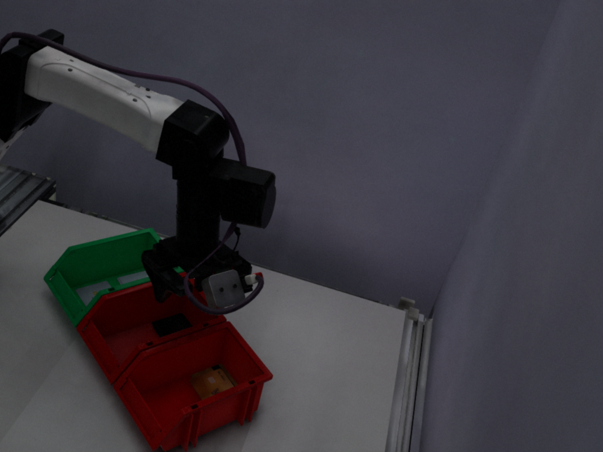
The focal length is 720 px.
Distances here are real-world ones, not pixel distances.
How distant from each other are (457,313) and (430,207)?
23.2 cm

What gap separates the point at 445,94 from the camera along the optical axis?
1125mm

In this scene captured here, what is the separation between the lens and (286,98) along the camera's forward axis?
1.19 metres

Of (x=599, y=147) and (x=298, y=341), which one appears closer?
(x=599, y=147)

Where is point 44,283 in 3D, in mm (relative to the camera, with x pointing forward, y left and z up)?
(1156, 410, -93)

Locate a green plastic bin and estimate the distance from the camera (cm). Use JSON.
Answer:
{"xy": [83, 256], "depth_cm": 113.4}

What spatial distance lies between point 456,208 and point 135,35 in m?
0.61

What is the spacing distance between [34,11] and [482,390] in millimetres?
934

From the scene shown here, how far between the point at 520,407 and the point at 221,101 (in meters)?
0.78

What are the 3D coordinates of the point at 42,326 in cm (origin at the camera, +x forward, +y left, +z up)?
(108.4, 38.8, -15.0)

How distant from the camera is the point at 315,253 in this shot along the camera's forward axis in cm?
134.5

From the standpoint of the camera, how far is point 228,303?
88.4 centimetres

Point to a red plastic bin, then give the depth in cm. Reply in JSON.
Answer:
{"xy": [115, 338], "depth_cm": 109.0}

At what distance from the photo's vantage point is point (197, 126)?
85.2cm

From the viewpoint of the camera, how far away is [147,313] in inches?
43.85

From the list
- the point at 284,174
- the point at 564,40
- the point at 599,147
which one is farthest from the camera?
the point at 284,174

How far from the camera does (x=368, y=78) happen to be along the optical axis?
113.8 centimetres

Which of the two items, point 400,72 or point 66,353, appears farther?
point 400,72

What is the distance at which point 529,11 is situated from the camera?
1.03 meters
